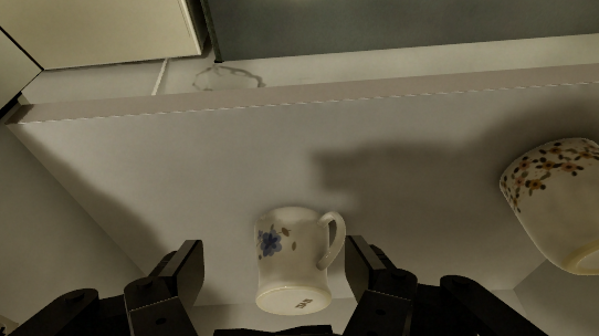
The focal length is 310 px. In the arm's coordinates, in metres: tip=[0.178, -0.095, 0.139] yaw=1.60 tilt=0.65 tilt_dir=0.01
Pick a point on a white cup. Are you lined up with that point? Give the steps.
White cup: at (590, 193)
Spot straight below the gripper: (276, 150)
Gap right in the image ~ 0.175 m
Gap up in the image ~ 0.008 m, ignoring height (the point only appears below the landing spot because of the viewpoint)
Image right, in the arm's axes = (cos(yaw), sin(yaw)) = (cos(1.60), sin(1.60)) = (-0.029, 1.000)
Image up, in the arm's axes = (-sin(yaw), cos(yaw)) = (-1.000, -0.029)
Move = gap right * image right + gap up * image up = 0.175 * (-0.029, 1.000) + 0.008 * (-1.000, -0.029) = (-0.013, 0.175) m
Target = tip + move = (0.178, -0.095) + (-0.013, 0.175) = (0.165, 0.080) m
Distance to move = sqrt((-0.013)**2 + 0.175**2) = 0.175 m
Lined up (within 0.02 m)? 0.175 >= 0.02, so no
